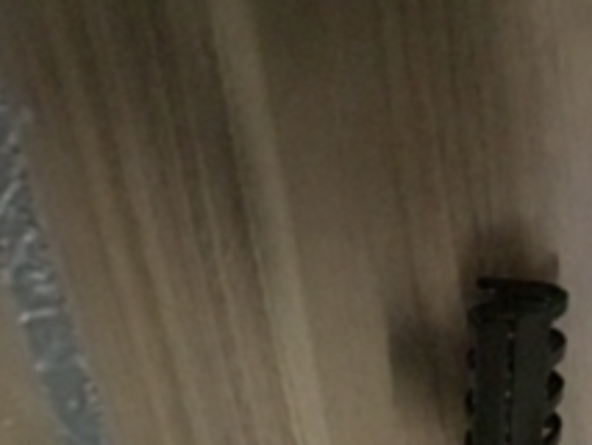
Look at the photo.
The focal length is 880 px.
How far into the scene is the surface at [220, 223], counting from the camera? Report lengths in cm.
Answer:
Approx. 26.1 cm
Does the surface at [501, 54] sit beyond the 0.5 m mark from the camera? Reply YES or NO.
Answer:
NO
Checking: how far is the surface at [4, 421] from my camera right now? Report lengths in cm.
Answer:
Approx. 31.0 cm
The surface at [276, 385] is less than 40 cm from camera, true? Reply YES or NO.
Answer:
YES
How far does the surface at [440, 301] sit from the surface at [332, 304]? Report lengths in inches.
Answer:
Approx. 1.3 in
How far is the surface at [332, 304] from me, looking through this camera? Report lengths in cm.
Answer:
Approx. 25.7 cm
